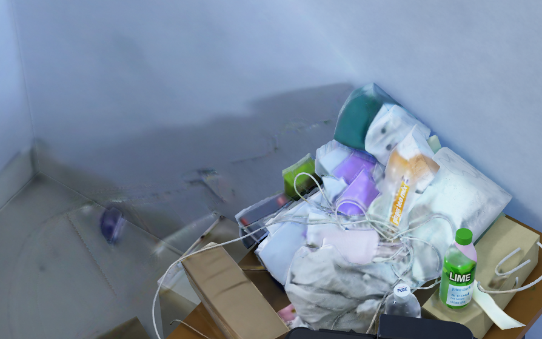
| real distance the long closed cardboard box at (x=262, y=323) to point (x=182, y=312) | 0.88 m |
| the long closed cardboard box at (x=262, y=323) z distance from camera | 4.42 m |
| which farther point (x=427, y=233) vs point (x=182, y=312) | point (x=182, y=312) |
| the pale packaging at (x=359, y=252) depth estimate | 4.41 m |
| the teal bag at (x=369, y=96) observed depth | 4.65 m |
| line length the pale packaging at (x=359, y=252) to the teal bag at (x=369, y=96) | 0.39 m |
